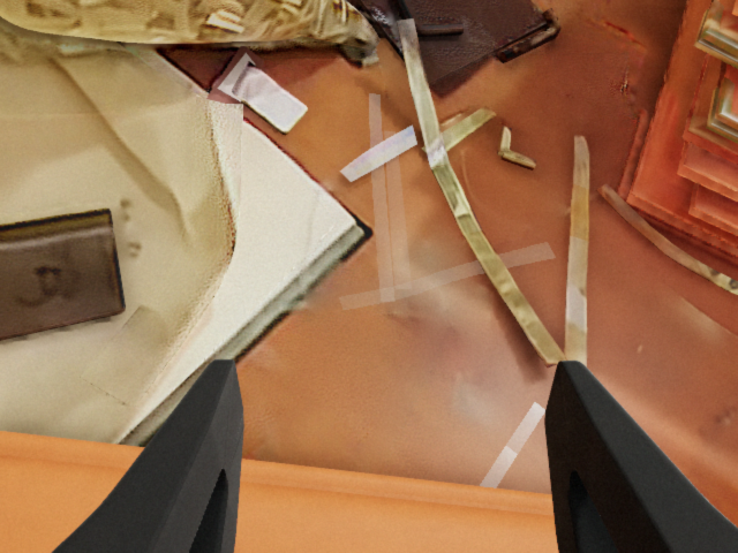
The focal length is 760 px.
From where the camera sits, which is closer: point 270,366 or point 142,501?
point 142,501

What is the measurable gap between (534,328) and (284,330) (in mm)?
101

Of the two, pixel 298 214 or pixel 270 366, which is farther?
pixel 298 214

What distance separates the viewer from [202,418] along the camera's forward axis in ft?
0.301

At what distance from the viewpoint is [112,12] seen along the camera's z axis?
0.294 metres

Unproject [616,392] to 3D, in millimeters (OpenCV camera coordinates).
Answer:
(101, 47, 311)

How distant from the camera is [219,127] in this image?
322mm

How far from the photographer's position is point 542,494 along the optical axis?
27.0cm

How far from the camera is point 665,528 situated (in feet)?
0.242

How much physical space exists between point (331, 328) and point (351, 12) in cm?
15.7

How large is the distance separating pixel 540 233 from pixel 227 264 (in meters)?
0.143

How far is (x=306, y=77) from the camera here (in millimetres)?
357

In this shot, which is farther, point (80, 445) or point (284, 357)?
point (284, 357)

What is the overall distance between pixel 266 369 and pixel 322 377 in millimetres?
21

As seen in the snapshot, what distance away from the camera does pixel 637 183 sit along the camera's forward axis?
0.354m

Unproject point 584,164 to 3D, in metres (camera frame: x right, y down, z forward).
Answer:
(0.103, -0.054, 0.366)

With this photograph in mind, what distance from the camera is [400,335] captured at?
30.2 centimetres

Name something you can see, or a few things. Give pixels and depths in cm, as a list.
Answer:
- clear strip (398, 252): 31.8 cm
- small white paper scrap (271, 96): 34.4 cm
- long yellowish strip (578, 204): 35.4 cm
- pale yellow strips (424, 110): 34.8 cm
